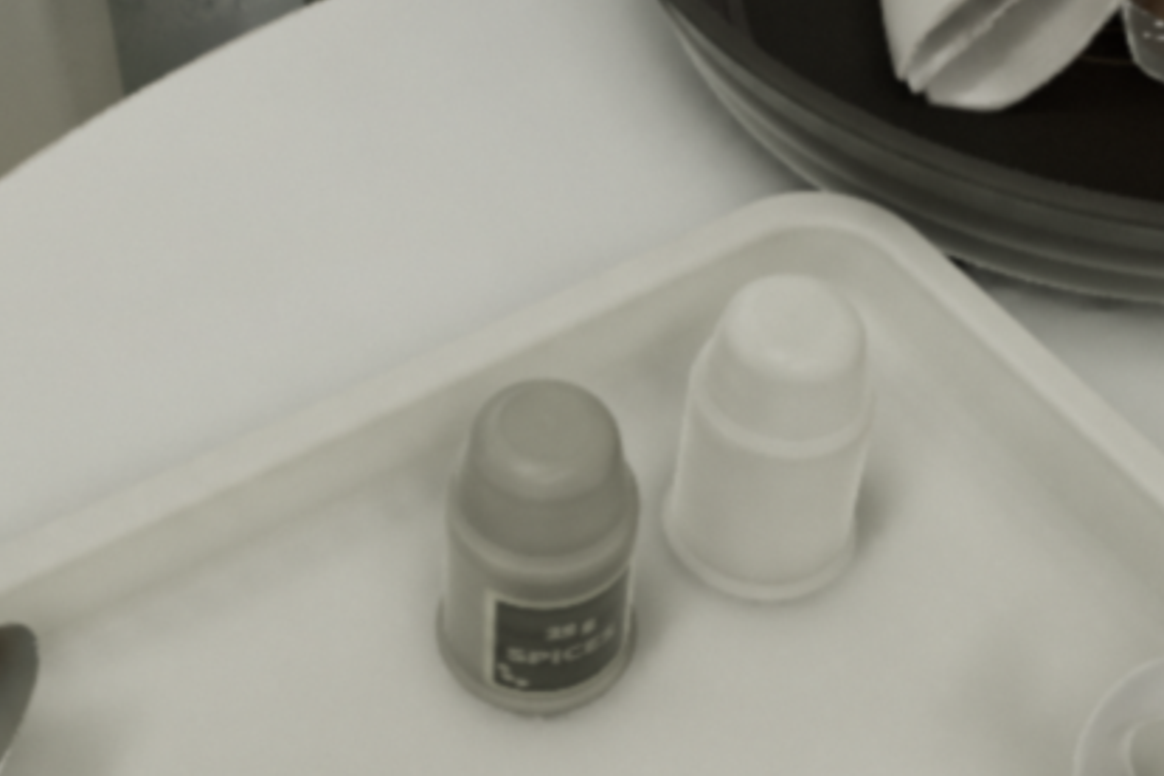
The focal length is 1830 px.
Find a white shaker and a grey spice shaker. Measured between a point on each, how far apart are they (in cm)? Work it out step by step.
White shaker: at (797, 411), depth ≈ 37.3 cm
Grey spice shaker: at (577, 507), depth ≈ 35.1 cm
Offset across the image ≈ 4.9 cm
Depth offset = 37.3 - 35.1 = 2.2 cm
Straight-line distance = √(offset across the image² + depth offset²) = √(4.9² + 2.2²) = 5.4 cm
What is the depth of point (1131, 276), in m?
0.46
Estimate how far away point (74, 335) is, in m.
0.48
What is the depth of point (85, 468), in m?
0.45
